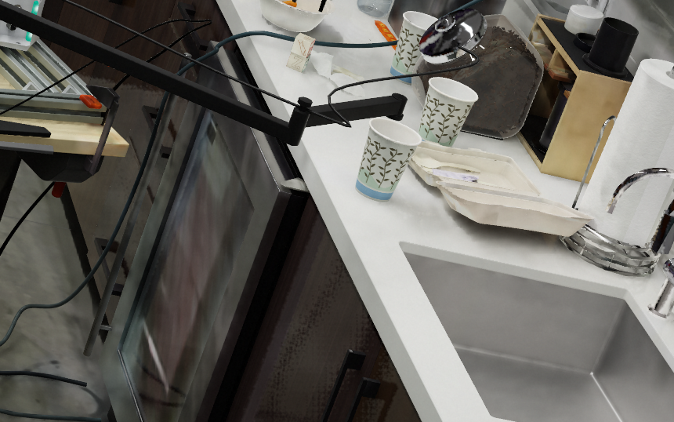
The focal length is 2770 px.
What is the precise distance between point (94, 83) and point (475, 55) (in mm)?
1856

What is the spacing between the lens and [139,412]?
196.92 inches

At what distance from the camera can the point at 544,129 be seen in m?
4.923

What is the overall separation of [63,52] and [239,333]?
1.779 m

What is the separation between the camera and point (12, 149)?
14.639ft

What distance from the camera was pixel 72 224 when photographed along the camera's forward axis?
609.8 centimetres

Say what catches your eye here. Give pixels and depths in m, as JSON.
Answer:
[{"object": "paper towel roll", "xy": [649, 140], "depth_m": 4.468}, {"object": "beige food container", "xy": [519, 209], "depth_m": 4.459}, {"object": "paper cup", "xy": [376, 160], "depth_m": 4.435}, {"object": "white small round container", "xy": [588, 16], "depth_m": 4.950}, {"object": "fridge door", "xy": [186, 379], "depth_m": 4.809}, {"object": "black cylinder", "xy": [619, 35], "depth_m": 4.789}]

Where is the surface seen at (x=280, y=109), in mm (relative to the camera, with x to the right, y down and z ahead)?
(-96, -174, 4735)

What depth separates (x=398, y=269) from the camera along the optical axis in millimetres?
4247

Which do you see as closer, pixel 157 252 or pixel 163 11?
pixel 157 252

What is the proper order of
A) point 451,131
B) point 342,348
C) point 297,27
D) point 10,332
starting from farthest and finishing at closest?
point 10,332
point 297,27
point 451,131
point 342,348

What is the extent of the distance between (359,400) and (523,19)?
4.837 ft

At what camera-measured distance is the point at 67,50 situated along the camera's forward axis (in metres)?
6.227

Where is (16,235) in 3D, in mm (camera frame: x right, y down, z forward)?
(-690, 53, 5949)

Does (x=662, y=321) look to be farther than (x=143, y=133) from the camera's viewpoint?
No

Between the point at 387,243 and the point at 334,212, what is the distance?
0.379 ft

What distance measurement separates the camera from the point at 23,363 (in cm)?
543.3

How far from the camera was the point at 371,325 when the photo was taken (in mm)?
4164
